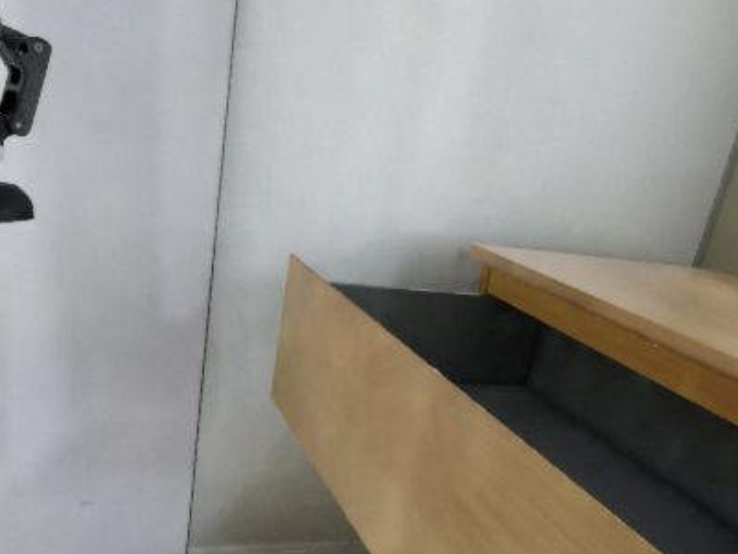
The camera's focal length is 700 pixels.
Identify whichever of the spot at pixel (516, 530) and the spot at pixel (256, 345) lies farther from the camera.
=> the spot at pixel (256, 345)
How far would I have to move to get from the spot at pixel (659, 72) to the spot at pixel (334, 81) in a straight line, in cm?
=> 54.9 centimetres
From the camera's point of view, which is nearer: the spot at pixel (334, 81) or the spot at pixel (472, 275)?
=> the spot at pixel (334, 81)
In this photo, does the spot at pixel (659, 72) lie less than 60 centimetres from the point the shot was taken from? Return a boolean.
=> false
what is distance between the spot at pixel (284, 409) and the spot at pixel (256, 345)
Answer in cm.
=> 20.1 centimetres
How far apart, point to point, are the spot at pixel (23, 363) and the spot at pixel (516, 530), in cm?
=> 69.2 centimetres
In this picture, how far from the camera is the spot at pixel (23, 363), in cm?
=> 87.5 centimetres
what is distance of the spot at pixel (284, 409) to the camera
Answer in cm.
=> 91.4 centimetres
